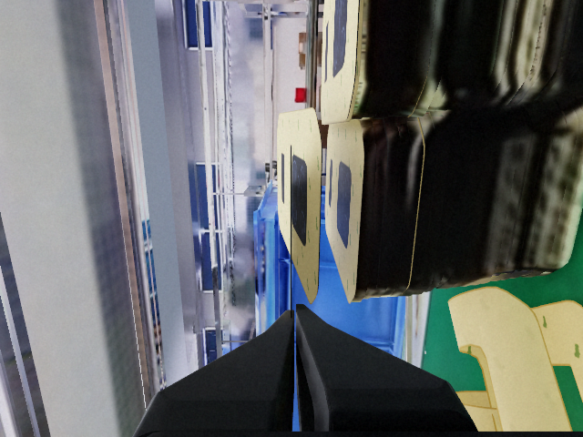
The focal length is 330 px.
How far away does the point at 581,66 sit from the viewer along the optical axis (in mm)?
132

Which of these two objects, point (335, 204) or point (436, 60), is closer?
point (436, 60)

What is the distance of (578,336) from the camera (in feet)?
0.481

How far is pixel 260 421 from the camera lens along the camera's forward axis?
0.045m

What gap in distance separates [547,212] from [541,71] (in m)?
0.059

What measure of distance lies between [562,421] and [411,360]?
0.219m

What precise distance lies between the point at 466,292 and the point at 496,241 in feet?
0.097

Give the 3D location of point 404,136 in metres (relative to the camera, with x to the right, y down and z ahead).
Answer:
(0.047, -0.034, 0.139)

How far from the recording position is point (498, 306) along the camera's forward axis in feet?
0.491

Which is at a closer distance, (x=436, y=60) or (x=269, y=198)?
(x=436, y=60)

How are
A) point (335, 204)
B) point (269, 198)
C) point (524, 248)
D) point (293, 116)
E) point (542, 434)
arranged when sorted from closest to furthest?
point (542, 434), point (524, 248), point (293, 116), point (335, 204), point (269, 198)

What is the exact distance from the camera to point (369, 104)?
13.3 cm

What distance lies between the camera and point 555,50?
0.414 feet

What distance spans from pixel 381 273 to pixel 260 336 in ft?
0.268

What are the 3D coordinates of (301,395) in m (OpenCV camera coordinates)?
(0.003, 0.052, 0.098)

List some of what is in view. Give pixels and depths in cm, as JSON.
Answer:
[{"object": "cream printed panel", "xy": [309, 170], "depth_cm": 14.9}]

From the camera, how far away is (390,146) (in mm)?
135

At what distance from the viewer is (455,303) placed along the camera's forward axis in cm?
16.8
